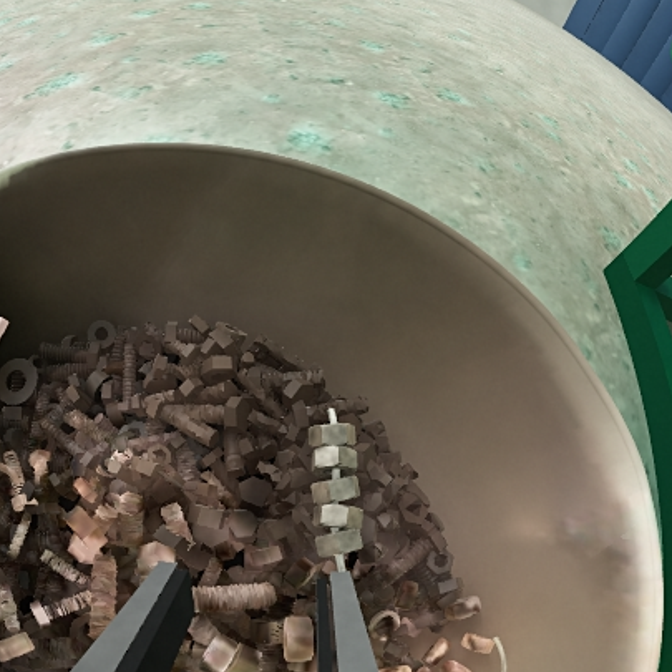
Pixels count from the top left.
Q1. Fingertips: closer than 20 cm to the small metal hardware at (158, 523)? Return a boolean.
A1. true

Q2. Does the robot need to move its hand up or down, as its camera sees things, to point at pixel (244, 161)?
A2. In my own camera frame, to point at pixel (244, 161) I have to go up.

Q3. After going 10 cm forward, am I still short of pixel (244, 161)? Return a boolean.
A3. false

